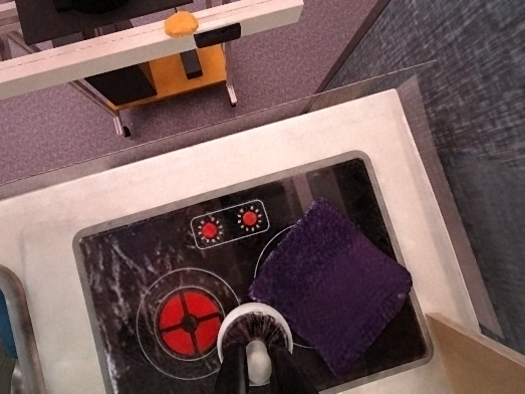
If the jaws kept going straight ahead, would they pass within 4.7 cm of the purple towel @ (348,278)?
No.
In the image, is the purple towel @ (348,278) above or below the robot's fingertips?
Above.
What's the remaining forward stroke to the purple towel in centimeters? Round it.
6
